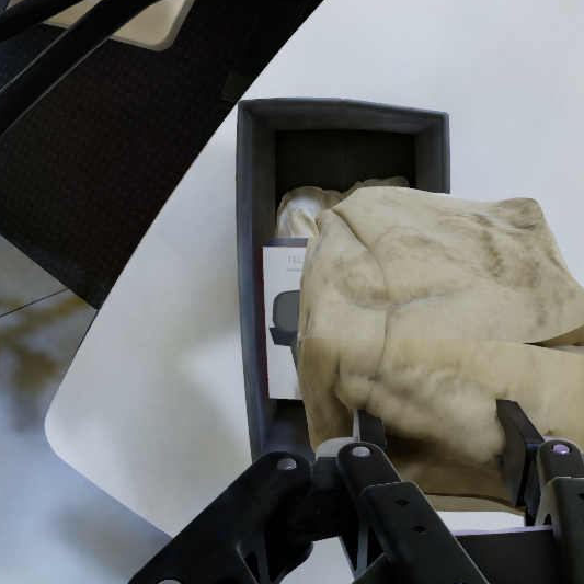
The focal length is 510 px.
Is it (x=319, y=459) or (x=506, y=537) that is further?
(x=319, y=459)

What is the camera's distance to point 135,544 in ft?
2.428

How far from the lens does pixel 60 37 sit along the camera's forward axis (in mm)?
61

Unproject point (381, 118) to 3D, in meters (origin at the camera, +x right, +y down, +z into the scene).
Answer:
(0.065, -0.132, 0.364)

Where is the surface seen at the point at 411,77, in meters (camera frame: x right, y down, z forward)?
(0.107, -0.206, 0.442)

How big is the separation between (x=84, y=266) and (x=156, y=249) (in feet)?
3.151

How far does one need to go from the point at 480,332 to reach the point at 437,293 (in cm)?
2.9

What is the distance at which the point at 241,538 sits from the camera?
0.089 m

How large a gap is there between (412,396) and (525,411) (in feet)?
0.126

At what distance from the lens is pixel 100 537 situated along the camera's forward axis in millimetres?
706

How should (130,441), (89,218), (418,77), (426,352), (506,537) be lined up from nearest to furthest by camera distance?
(506,537), (426,352), (418,77), (130,441), (89,218)

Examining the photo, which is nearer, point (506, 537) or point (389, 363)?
point (506, 537)

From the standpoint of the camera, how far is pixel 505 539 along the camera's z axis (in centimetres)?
8.4

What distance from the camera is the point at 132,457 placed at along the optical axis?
545 millimetres

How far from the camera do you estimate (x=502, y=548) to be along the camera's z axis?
8.1cm

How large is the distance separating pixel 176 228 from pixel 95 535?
1.749 feet

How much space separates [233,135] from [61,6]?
1.400 feet

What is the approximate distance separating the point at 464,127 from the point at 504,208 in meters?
0.242

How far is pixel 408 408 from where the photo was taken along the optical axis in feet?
0.487

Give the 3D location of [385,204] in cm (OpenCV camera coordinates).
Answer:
(4.8, -4.6, 25.8)

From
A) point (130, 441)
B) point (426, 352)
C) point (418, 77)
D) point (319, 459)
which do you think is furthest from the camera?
point (130, 441)

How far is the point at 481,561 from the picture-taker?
78 millimetres
